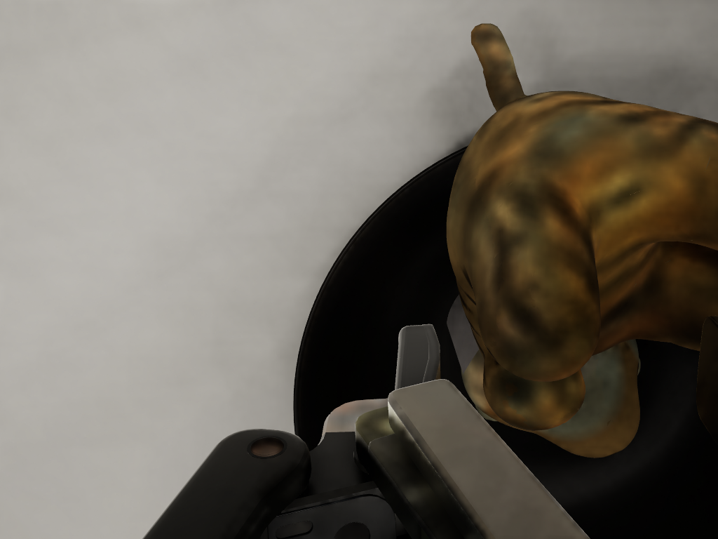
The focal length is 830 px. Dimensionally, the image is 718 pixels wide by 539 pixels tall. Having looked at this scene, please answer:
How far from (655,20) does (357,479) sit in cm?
22.7

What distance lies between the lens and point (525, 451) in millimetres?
309

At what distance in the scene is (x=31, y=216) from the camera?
30.7 centimetres

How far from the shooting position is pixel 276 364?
31.3 cm

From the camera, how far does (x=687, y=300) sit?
0.224 meters

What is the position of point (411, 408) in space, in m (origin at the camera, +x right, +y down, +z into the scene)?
(0.007, 0.019, 0.114)

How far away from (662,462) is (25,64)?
0.891 ft

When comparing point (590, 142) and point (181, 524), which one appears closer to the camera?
point (181, 524)

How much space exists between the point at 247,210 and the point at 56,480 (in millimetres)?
131

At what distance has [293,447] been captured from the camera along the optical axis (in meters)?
0.119

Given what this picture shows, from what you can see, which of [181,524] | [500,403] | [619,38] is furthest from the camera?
[619,38]

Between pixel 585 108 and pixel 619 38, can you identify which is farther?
pixel 619 38

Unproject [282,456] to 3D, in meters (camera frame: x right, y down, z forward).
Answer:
(-0.011, 0.026, 0.117)

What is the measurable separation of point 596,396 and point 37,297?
204 mm

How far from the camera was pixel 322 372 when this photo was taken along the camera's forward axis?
0.895 feet

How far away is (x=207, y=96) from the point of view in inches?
11.71

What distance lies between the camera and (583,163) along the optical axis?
18.7cm
